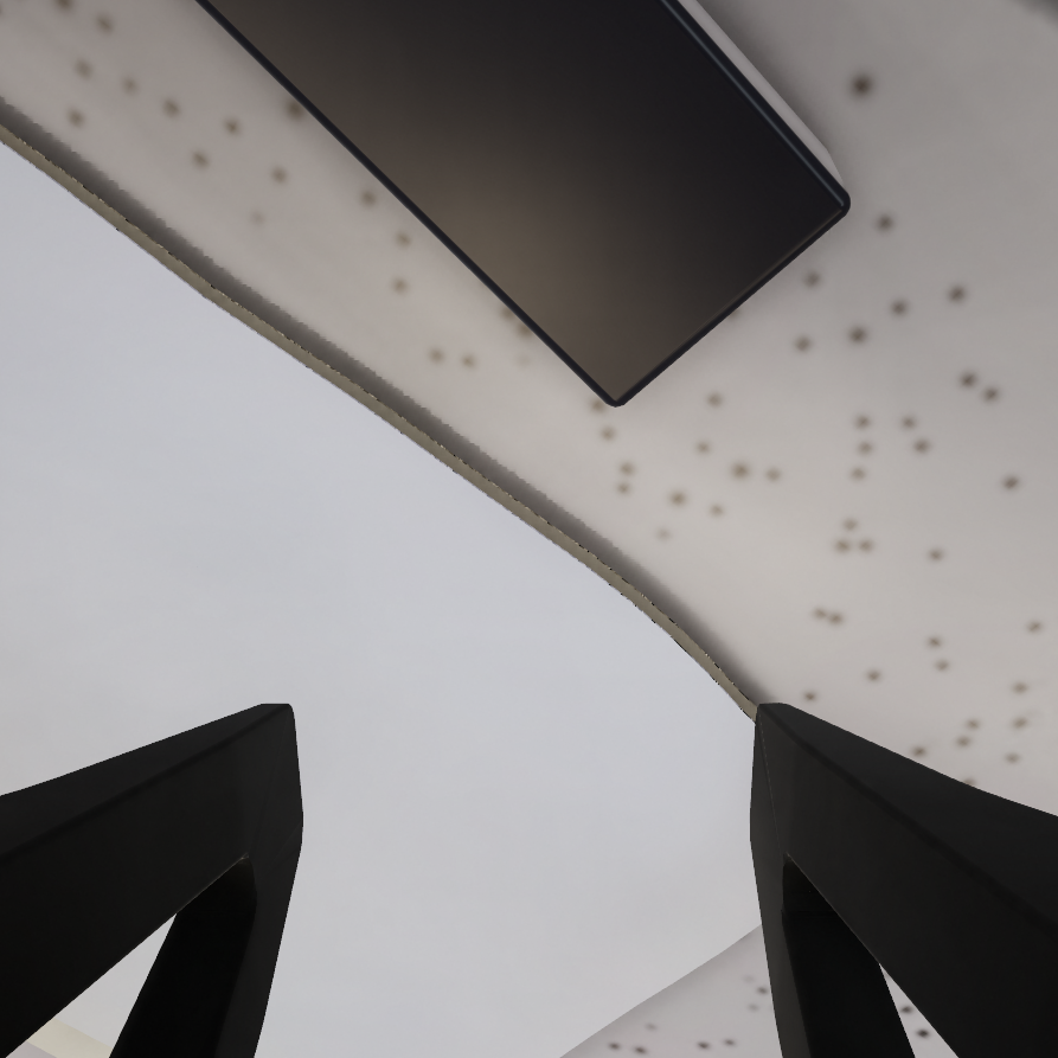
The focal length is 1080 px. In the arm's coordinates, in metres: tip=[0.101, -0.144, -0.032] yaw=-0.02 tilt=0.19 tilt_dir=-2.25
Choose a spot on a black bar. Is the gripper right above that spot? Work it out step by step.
Black bar: pixel (524, 38)
Going straight down, the gripper lands at: (594, 463)
Error right in the picture ≈ -0.004 m
Error up in the picture ≈ 0.060 m
Picture right, in the arm's axes = (cos(yaw), sin(yaw)) = (cos(-0.02), sin(-0.02)) = (1.000, -0.020)
Picture up, in the arm's axes = (-sin(yaw), cos(yaw)) = (0.020, 1.000)
Move = error right · picture right + error up · picture up = -0.004 · (1.000, -0.020) + 0.060 · (0.020, 1.000) = (-0.003, 0.060) m
New position = tip + move = (0.101, -0.144) + (-0.003, 0.060) = (0.098, -0.084) m
Distance to move = √((-0.003)² + 0.060²) = 0.060 m
Lined up (within 0.02 m)? 0.060 ≥ 0.02, so no
